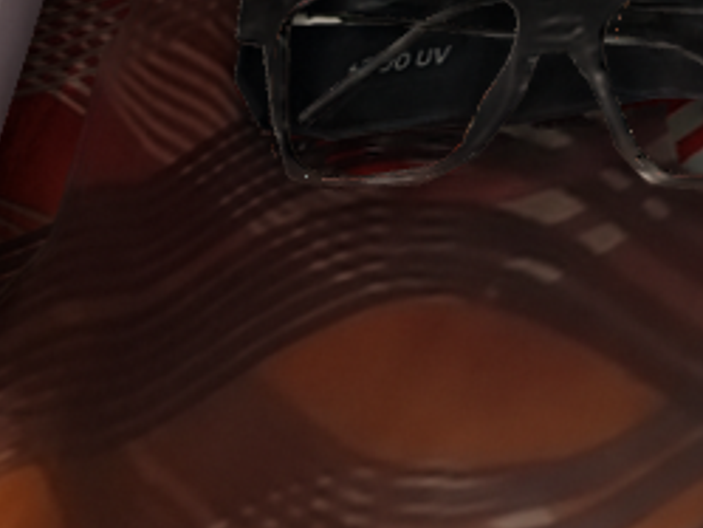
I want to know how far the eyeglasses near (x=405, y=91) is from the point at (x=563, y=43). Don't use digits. four centimetres
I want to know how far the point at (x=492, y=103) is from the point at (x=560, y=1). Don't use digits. three centimetres
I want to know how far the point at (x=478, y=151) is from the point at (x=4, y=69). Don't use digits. twelve centimetres
